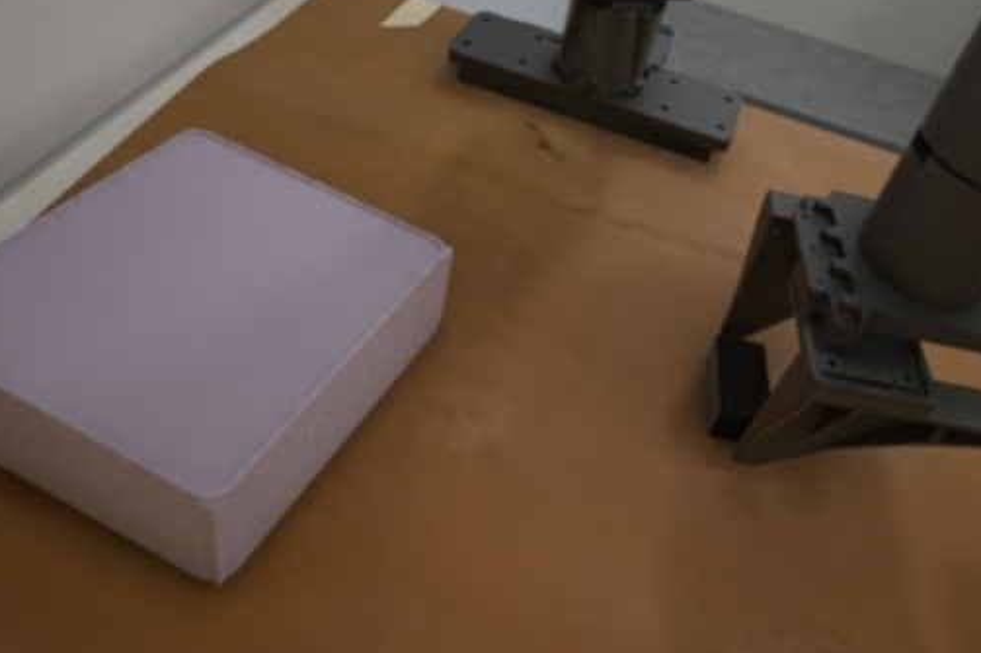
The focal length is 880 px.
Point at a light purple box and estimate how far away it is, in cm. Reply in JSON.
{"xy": [172, 369], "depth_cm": 30.9}
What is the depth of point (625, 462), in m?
0.39
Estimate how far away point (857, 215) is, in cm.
37.3
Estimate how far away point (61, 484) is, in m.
0.31
